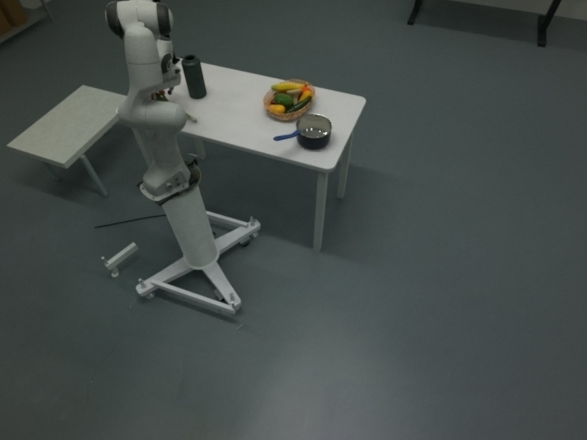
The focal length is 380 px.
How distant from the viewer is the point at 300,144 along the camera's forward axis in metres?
1.777

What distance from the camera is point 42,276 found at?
2227 mm

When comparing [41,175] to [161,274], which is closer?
[161,274]

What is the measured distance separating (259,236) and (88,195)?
125.8 cm

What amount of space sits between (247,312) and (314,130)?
40.96 inches

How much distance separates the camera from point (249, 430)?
5.693 ft

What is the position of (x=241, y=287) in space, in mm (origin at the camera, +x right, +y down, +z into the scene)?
(-302, 389, 2178)

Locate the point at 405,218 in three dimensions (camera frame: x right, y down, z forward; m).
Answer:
(0.731, -0.011, 2.479)

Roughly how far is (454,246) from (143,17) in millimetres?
2028

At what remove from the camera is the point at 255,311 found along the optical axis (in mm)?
2086

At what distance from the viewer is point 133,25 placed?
1263mm

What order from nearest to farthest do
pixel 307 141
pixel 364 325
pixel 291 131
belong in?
pixel 307 141 → pixel 291 131 → pixel 364 325

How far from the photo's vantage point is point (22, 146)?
7.606 feet

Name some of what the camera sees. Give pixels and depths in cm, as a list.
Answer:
- dark blue saucepan (318,129): 185.8 cm
- dark grey vase (191,61): 186.9 cm
- side table (79,134): 238.7 cm
- woven tan basket (304,110): 191.0 cm

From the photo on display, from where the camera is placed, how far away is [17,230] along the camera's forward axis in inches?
95.96

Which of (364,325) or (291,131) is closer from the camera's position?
(291,131)

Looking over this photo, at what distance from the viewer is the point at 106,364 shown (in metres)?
1.918

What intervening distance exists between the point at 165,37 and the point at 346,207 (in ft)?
4.773
